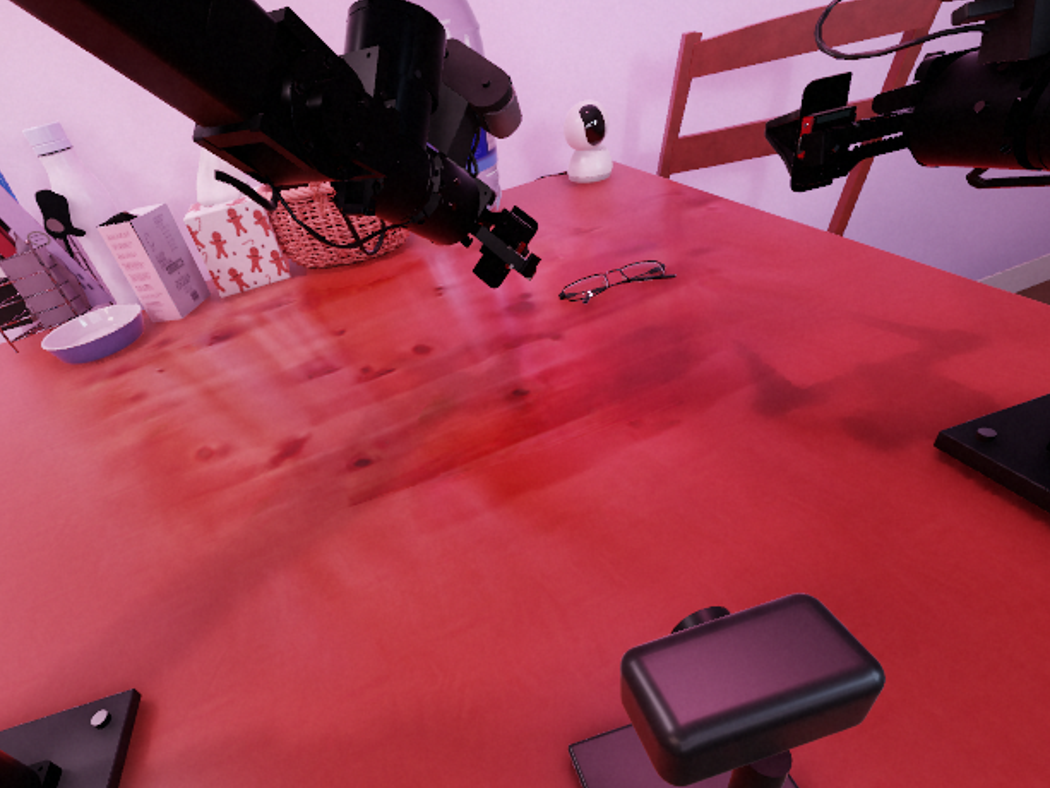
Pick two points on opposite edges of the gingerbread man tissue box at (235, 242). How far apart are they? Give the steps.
Physical span ≈ 11.6 cm
Opposite edges: (202, 258), (272, 227)
Apparent span = √((272 − 202)² + (258 − 227)²) = 77 px
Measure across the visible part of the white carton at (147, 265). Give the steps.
Physical span ≈ 10.3 cm
Opposite edges: (126, 278), (186, 243)
Apparent span = √((186 − 126)² + (278 − 243)²) = 69 px
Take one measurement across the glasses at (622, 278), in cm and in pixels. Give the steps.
Physical span ≈ 12.7 cm
Opposite edges: (558, 297), (665, 266)
Apparent span = √((665 − 558)² + (297 − 266)²) = 111 px
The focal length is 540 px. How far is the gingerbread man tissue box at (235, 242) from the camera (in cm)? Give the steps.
Distance from the camera = focal length × physical span ÷ apparent span = 540 × 11.6 ÷ 77 = 81.4 cm
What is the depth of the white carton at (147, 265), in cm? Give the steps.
Distance from the camera = focal length × physical span ÷ apparent span = 540 × 10.3 ÷ 69 = 80.6 cm
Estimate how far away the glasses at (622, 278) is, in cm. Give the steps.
Distance from the camera = focal length × physical span ÷ apparent span = 540 × 12.7 ÷ 111 = 61.8 cm
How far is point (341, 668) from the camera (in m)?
0.303
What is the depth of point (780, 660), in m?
0.137
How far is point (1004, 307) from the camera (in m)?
0.438
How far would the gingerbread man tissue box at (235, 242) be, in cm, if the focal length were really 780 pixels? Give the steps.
Distance from the camera = focal length × physical span ÷ apparent span = 780 × 11.6 ÷ 77 = 117.5 cm
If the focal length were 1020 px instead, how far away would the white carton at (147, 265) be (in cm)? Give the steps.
Distance from the camera = focal length × physical span ÷ apparent span = 1020 × 10.3 ÷ 69 = 152.3 cm
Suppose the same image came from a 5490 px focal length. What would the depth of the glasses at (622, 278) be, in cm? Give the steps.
Distance from the camera = focal length × physical span ÷ apparent span = 5490 × 12.7 ÷ 111 = 628.1 cm
